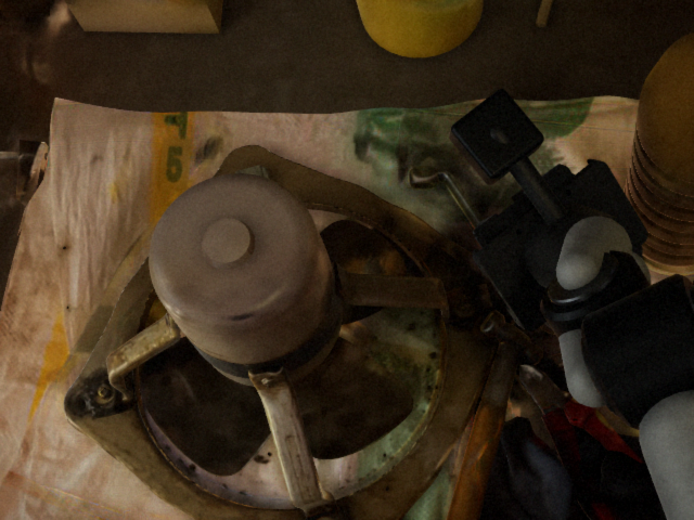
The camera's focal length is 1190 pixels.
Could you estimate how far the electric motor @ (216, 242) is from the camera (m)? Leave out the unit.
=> 0.697
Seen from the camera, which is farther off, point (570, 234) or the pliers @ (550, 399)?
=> pliers @ (550, 399)
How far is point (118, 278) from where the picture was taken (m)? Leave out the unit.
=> 0.951
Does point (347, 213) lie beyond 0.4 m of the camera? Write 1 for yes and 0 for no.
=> 1
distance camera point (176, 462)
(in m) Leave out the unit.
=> 0.894
